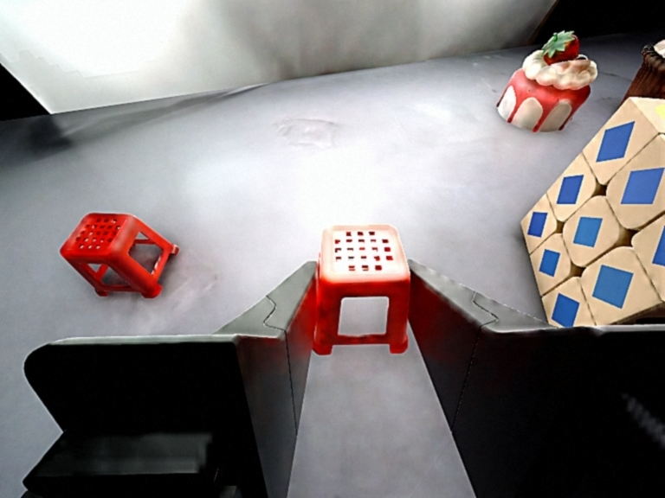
Q: Are the camera and the red toy stool at 395,285 separated by more than 20 centimetres?
A: no
Q: Which is the more distant of point 512,409 and point 432,102? Reply in plain English.
A: Seen from the camera, of point 512,409 and point 432,102 the further one is point 432,102.
Q: Give the depth of point 158,99 relative to the camera. Reply in plain English.
A: The range from the camera to point 158,99 is 29.6 centimetres.
Q: How far away does point 238,311 sit from the point where this was shot? Reply in plain English.
A: Measured from the camera, point 238,311 is 15.9 centimetres away.
